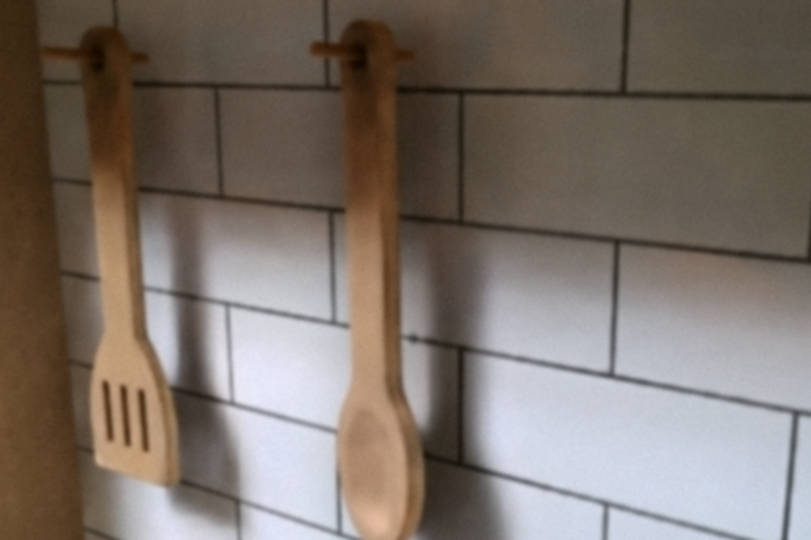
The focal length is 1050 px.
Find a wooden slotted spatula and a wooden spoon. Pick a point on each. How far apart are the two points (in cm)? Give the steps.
Wooden slotted spatula: pixel (135, 412), depth: about 37.4 cm
Wooden spoon: pixel (370, 457), depth: about 31.7 cm
Offset across the image: about 8.7 cm
Depth offset = 37.4 - 31.7 = 5.7 cm
Straight-line distance = sqrt(offset across the image^2 + depth offset^2) = sqrt(8.7^2 + 5.7^2) = 10.4 cm
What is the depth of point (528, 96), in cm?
28.2
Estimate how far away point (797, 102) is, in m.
0.241
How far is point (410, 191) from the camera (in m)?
0.312
